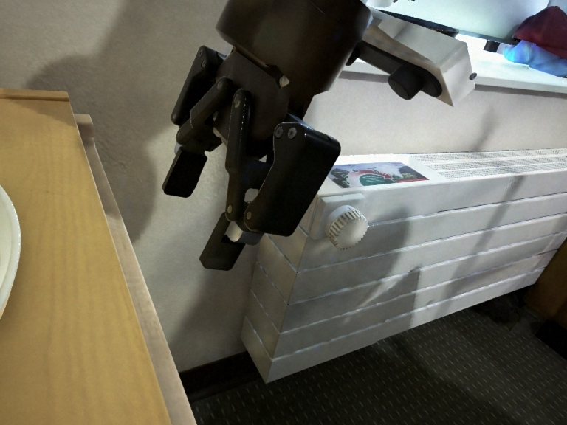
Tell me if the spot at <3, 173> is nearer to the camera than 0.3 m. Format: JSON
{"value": true}
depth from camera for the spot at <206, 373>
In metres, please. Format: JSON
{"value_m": 0.871}
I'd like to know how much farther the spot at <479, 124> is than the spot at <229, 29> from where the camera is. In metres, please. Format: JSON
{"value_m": 0.686}
